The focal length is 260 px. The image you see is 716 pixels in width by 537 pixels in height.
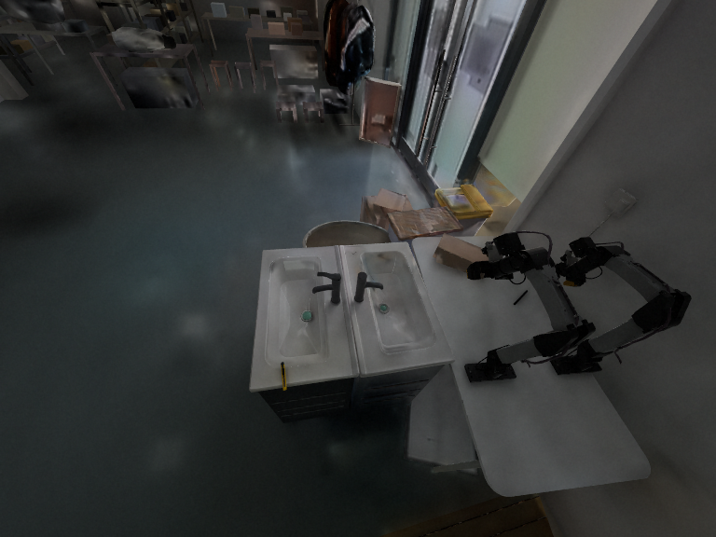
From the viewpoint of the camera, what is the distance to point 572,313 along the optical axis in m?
0.688

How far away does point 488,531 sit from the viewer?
134.0cm

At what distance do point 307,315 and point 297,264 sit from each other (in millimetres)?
283

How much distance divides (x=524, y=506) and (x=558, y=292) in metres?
1.465

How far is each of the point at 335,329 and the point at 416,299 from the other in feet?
1.441

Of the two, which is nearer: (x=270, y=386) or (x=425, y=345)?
(x=270, y=386)

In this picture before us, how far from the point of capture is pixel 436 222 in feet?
5.789

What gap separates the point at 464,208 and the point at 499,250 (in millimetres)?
1486

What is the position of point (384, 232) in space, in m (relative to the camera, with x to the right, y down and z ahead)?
(0.201, -0.271, 1.935)

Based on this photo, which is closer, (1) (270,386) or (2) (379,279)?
(1) (270,386)

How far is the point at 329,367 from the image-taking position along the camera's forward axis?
1005 mm

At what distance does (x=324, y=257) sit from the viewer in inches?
54.10

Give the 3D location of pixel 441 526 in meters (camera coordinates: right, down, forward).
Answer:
(0.431, 1.332, 1.322)

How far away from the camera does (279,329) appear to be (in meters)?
1.200

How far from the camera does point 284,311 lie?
127.4 cm

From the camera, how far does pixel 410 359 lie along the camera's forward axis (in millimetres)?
1049

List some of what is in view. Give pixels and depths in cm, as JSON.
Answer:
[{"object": "white sink", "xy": [399, 302], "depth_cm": 136.7}]
